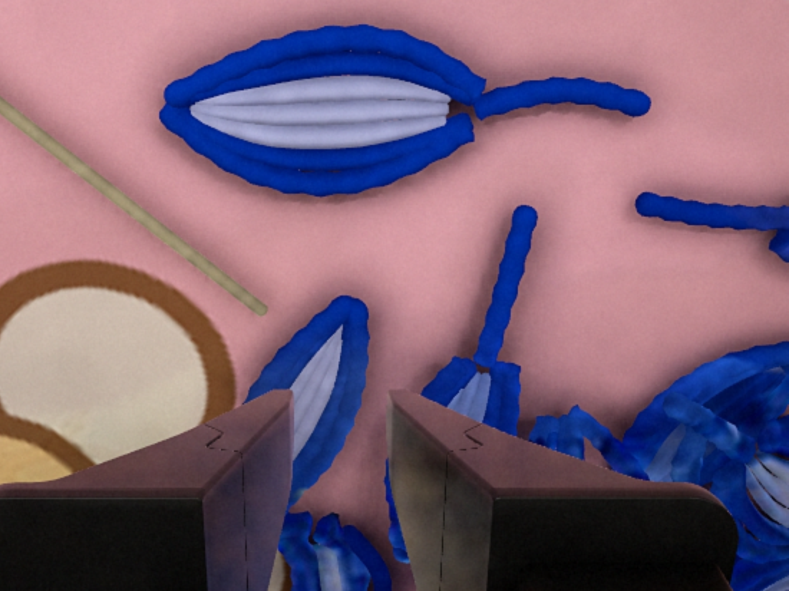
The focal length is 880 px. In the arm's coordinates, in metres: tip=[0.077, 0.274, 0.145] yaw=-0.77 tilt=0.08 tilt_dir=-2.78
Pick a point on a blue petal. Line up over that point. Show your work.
Blue petal: pixel (498, 395)
Going straight down, the gripper lands at: (345, 284)
Gap right in the picture ≈ 0.040 m
Gap up in the picture ≈ -0.024 m
Picture right, in the arm's axes = (cos(yaw), sin(yaw)) = (cos(-0.77), sin(-0.77)) = (0.718, -0.696)
Picture up, in the arm's axes = (-sin(yaw), cos(yaw)) = (0.696, 0.718)
Move = gap right × picture right + gap up × picture up = 0.040 × (0.718, -0.696) + (-0.024) × (0.696, 0.718) = (0.012, -0.045) m
New position = tip + move = (0.077, 0.274) + (0.012, -0.045) = (0.089, 0.229) m
Length of the move = √(0.012² + (-0.045)²) = 0.047 m
Already lined up (within 0.02 m)? 0.047 ≥ 0.02, so no
